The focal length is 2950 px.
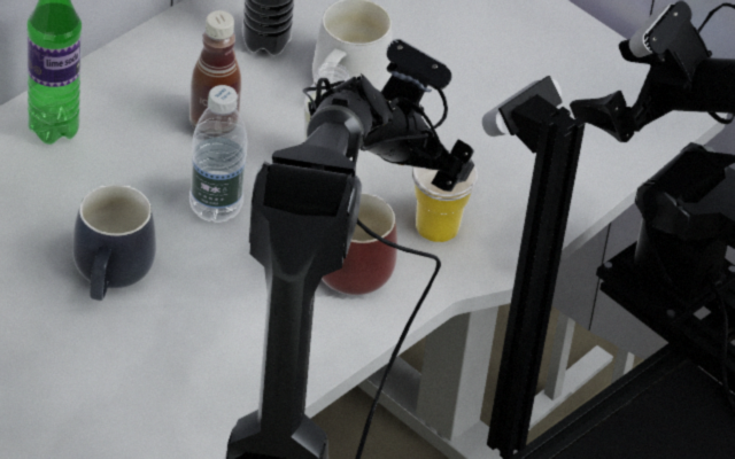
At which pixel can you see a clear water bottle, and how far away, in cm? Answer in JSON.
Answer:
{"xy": [209, 176], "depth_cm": 327.6}

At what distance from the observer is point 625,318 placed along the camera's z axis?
3.960 m

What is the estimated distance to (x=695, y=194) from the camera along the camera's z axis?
3.180m

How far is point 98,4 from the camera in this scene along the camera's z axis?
3469mm

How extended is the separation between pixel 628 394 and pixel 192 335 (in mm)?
479

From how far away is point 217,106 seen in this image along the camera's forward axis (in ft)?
10.559

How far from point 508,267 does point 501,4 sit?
0.450 metres

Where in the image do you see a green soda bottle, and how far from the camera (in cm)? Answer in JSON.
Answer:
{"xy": [54, 114], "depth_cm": 335.8}

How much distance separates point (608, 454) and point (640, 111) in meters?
0.369

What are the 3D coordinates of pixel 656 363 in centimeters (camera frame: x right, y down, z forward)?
(31.8, 14.7, 325.4)

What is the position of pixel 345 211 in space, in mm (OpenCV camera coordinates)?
(-21, -17, 2752)

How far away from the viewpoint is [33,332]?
3196 mm

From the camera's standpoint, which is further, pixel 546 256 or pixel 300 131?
pixel 300 131

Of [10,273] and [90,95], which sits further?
[90,95]

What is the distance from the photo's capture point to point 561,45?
3591 mm

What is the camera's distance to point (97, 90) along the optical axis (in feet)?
11.383

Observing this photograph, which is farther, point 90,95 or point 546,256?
point 90,95

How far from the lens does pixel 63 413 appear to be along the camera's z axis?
3.119 m

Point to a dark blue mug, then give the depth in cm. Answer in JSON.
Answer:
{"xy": [122, 212], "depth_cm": 327.4}

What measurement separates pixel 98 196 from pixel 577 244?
55.4 cm
